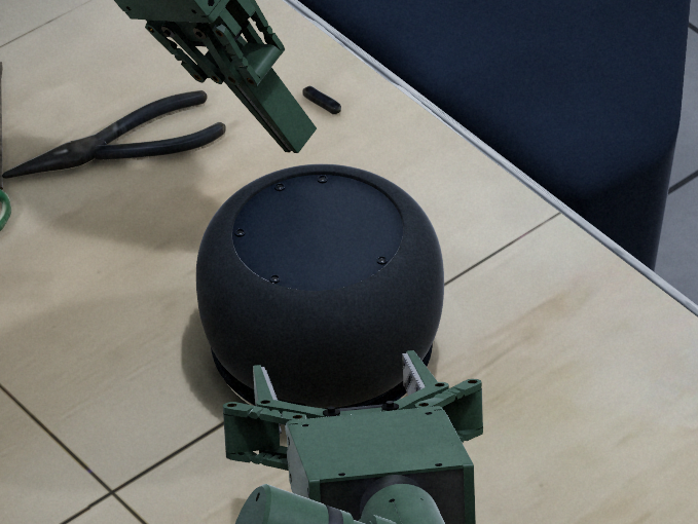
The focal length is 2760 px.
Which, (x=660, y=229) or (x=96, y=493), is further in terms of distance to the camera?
(x=660, y=229)

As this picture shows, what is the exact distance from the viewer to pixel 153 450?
181.8cm

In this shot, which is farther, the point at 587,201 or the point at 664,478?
the point at 587,201

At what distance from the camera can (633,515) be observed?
178.1cm

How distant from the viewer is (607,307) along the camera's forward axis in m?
1.914

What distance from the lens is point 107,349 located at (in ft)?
6.174

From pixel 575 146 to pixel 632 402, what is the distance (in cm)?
26.1

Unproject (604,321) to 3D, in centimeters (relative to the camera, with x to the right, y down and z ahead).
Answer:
(17.7, 4.1, 190.5)

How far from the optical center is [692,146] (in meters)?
3.396

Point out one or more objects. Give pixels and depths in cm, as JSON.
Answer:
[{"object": "black pliers", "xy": [93, 143], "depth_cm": 201.4}]

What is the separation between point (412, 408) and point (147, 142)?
1.528ft

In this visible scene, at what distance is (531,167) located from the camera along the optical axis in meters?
2.033

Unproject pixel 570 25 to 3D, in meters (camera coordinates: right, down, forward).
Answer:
(0.171, -0.184, 2.137)

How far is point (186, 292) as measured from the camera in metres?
1.921

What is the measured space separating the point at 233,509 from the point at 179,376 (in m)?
0.123

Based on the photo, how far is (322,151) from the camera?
2025 mm

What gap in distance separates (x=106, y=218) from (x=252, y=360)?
242 millimetres
